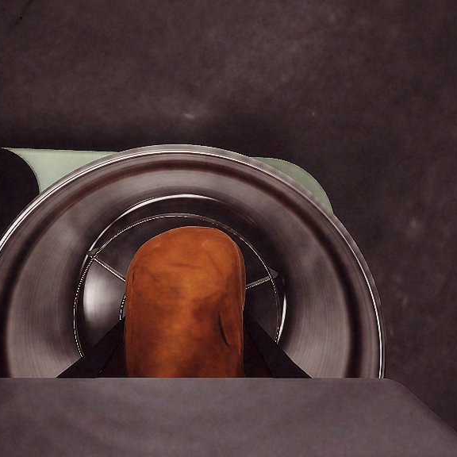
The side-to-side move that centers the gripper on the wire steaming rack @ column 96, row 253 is 48 mm left.
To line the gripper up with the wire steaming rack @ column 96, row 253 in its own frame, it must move 16 mm up.
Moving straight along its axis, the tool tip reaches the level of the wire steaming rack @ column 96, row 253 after 35 mm.
